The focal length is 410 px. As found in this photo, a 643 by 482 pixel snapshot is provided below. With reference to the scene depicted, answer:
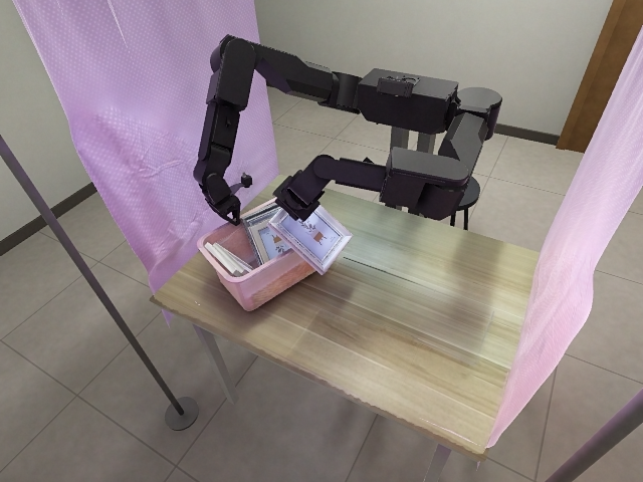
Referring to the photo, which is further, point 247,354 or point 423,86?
point 247,354

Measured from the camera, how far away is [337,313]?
1177 millimetres

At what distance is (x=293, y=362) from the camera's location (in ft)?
3.527

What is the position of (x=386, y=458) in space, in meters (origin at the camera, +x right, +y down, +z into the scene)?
(0.248, 0.833, 1.581)

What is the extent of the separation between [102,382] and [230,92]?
1.516m

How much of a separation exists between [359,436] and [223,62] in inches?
56.07

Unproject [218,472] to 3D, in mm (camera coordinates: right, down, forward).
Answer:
(-393, 884, 1577)

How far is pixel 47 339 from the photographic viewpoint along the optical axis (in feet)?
6.735

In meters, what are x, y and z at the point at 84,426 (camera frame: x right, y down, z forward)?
(-0.992, 0.777, 1.732)

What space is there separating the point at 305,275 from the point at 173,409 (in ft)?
3.183

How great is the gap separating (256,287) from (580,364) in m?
1.534

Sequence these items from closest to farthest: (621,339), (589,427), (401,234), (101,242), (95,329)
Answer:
(401,234)
(589,427)
(621,339)
(95,329)
(101,242)

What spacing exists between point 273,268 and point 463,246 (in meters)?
0.628

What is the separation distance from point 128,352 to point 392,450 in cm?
128.6

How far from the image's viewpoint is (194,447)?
164.8 centimetres

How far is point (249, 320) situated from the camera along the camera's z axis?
117.5 centimetres

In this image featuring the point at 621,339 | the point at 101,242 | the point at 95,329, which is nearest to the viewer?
the point at 621,339

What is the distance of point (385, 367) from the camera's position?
1.051m

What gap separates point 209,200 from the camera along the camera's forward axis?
1.129m

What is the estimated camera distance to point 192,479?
156.4cm

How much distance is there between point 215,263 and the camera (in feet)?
3.612

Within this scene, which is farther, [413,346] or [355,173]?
[413,346]

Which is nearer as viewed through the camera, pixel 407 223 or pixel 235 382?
pixel 407 223
